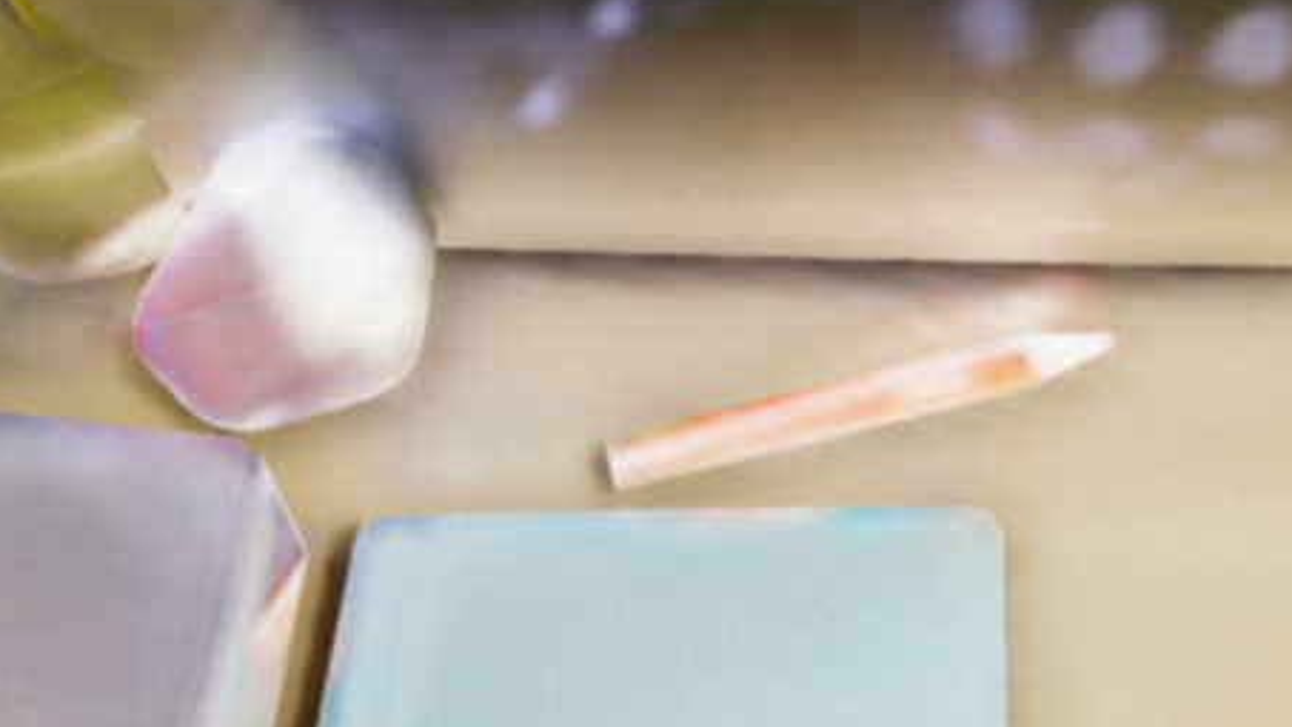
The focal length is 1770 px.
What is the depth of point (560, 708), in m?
0.222
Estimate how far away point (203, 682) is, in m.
0.213
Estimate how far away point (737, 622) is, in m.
0.227
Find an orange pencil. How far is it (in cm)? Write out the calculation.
Position in the image: (723, 437)
Opposite edges: (610, 463), (1114, 339)
Apparent size = √((1114 - 610)² + (463 - 339)²) = 519 px
True size ≈ 7.5 cm
Depth = focal length · true size / apparent size = 1770 · 7.5 / 519 = 25.6 cm
